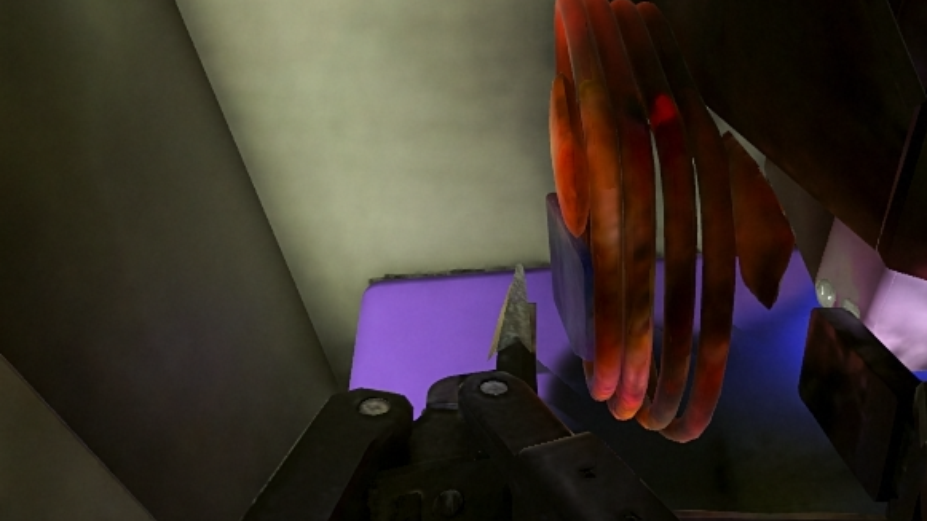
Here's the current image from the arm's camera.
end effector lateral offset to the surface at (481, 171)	4.7 cm to the left.
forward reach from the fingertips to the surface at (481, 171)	13.6 cm.
